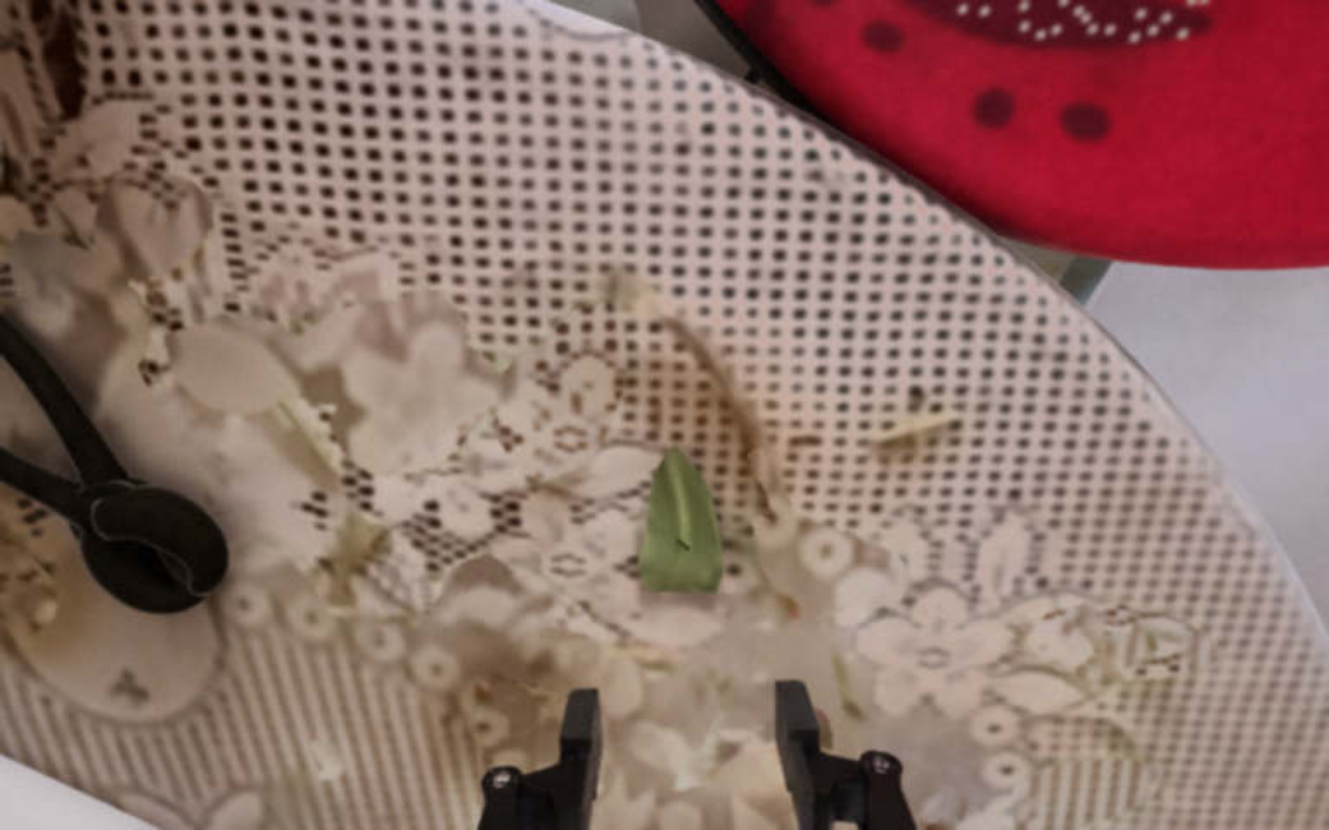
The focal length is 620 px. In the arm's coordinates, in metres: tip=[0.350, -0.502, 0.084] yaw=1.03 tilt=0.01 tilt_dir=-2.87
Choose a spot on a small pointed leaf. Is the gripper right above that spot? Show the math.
Small pointed leaf: at (698, 557)
Spot straight below the gripper: (680, 575)
Offset right in the image ≈ 0.007 m
Offset up in the image ≈ 0.008 m
Image right, in the arm's axes = (cos(yaw), sin(yaw)) = (cos(1.03), sin(1.03)) = (0.515, 0.857)
Image up, in the arm's axes = (-sin(yaw), cos(yaw)) = (-0.857, 0.515)
Move = offset right × image right + offset up × image up = 0.007 × (0.515, 0.857) + 0.008 × (-0.857, 0.515) = (-0.003, 0.010) m
Goal = tip + move = (0.350, -0.502) + (-0.003, 0.010) = (0.347, -0.492) m
Length of the move = √((-0.003)² + 0.010²) = 0.010 m
Lined up (within 0.02 m)? 0.010 < 0.02, so yes
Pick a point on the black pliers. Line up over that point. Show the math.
Black pliers: at (118, 555)
Spot straight below the gripper: (680, 575)
Offset right in the image ≈ -0.199 m
Offset up in the image ≈ 0.024 m
Image right, in the arm's axes = (cos(yaw), sin(yaw)) = (cos(1.03), sin(1.03)) = (0.515, 0.857)
Image up, in the arm's axes = (-sin(yaw), cos(yaw)) = (-0.857, 0.515)
Move = offset right × image right + offset up × image up = -0.199 × (0.515, 0.857) + 0.024 × (-0.857, 0.515) = (-0.123, -0.158) m
Goal = tip + move = (0.350, -0.502) + (-0.123, -0.158) = (0.227, -0.660) m
Length of the move = √((-0.123)² + (-0.158)²) = 0.200 m
Already lined up (within 0.02 m)? 0.200 ≥ 0.02, so no
